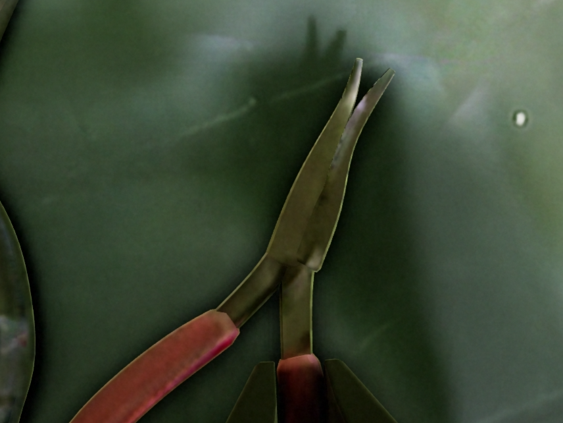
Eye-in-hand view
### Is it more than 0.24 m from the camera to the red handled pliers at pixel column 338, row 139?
no

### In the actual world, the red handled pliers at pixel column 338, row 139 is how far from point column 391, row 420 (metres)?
0.054 m

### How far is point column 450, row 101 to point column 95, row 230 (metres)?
0.086 m

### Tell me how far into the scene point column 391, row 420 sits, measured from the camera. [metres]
0.081 m

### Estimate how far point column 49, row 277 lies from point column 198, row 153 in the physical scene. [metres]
0.043 m

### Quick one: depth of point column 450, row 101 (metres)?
0.141 m

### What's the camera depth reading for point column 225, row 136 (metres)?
0.141 m

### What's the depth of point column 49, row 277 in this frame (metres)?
0.136 m

